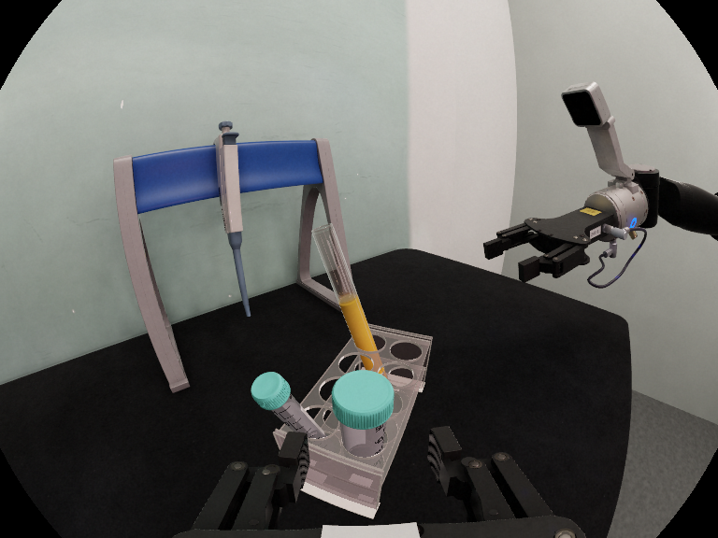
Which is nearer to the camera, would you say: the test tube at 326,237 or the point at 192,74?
Comparing how far the test tube at 326,237 and the point at 192,74 are from the camera, the nearer is the test tube at 326,237.
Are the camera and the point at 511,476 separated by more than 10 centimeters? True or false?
False
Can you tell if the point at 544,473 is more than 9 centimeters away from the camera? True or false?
True
